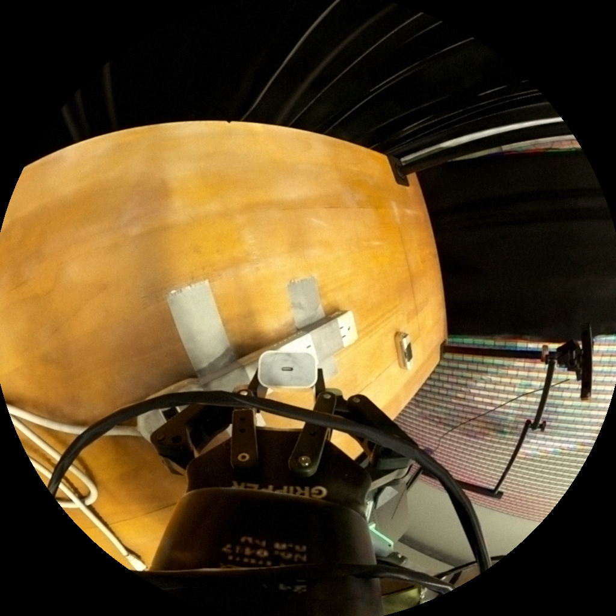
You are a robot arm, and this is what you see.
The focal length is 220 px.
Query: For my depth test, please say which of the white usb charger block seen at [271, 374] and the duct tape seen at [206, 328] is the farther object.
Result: the duct tape
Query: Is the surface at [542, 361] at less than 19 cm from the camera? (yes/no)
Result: no
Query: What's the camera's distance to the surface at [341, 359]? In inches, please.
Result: roughly 12.6 in
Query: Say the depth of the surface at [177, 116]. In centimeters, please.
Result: roughly 19.0 cm
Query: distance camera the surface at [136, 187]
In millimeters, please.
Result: roughly 154 mm
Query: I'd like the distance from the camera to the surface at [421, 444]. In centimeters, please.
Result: roughly 102.5 cm
